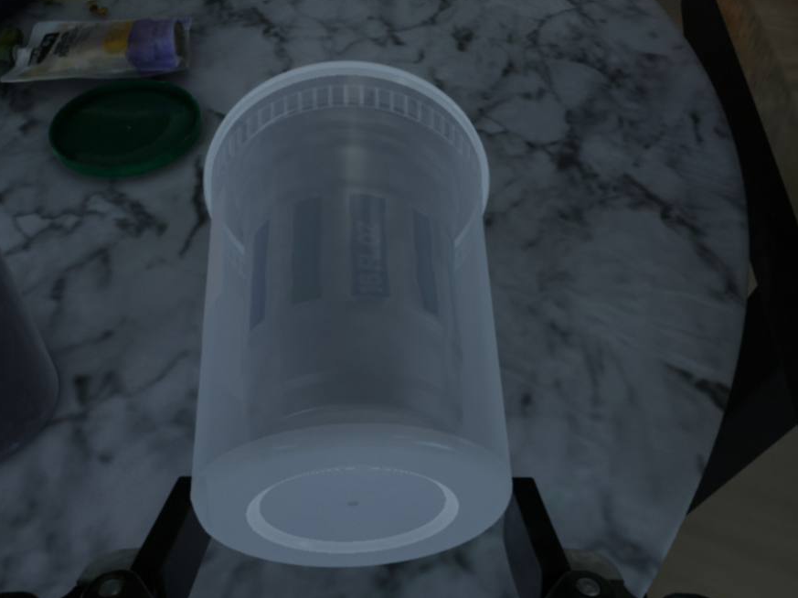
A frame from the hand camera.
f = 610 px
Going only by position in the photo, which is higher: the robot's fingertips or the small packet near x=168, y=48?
In the photo, the small packet near x=168, y=48 appears higher than the robot's fingertips.
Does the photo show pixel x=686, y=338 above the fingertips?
Yes.
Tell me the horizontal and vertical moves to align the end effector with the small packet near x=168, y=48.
Slide 0.12 meters to the left and 0.14 meters up.
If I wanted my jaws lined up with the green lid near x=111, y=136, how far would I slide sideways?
I'd say 0.15 meters to the left.
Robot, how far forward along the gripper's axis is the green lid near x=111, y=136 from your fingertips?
0.22 meters along the approach axis.
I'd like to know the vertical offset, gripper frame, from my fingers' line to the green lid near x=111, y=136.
Just 0.09 meters up.
